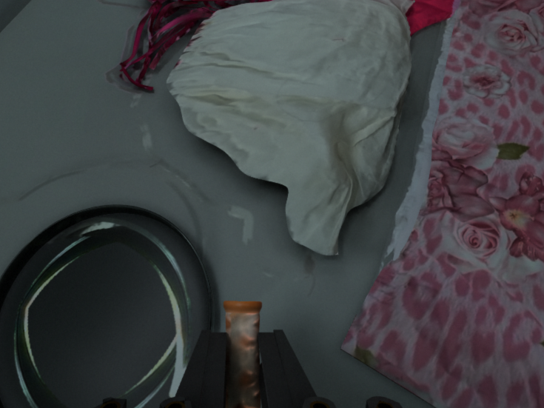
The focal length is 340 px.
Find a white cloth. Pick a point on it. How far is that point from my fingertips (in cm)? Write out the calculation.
Where the fingertips would meet: at (242, 355), depth ≈ 16.2 cm
White cloth: at (256, 80), depth ≈ 29.9 cm
Ahead = object depth − fingertip depth = 29.9 − 16.2 = 13.7 cm
Right of the fingertips ≈ 1.6 cm
Down from the fingertips ≈ -18.2 cm
Straight-line distance = √(ahead² + right² + down²) = √(13.7² + 1.6² + (-18.2)²) = 22.8 cm
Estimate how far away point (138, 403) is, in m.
0.245
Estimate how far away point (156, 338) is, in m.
0.262
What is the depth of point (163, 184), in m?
0.318
